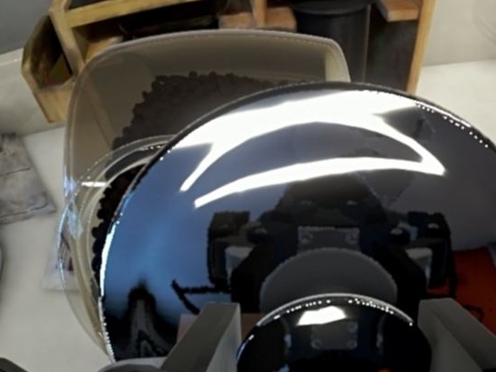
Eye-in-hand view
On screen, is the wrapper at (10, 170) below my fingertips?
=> No.
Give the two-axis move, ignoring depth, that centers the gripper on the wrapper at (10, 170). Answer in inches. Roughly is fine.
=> 13 inches left / 1 inch up.
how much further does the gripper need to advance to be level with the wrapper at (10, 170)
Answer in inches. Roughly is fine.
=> 12 inches.
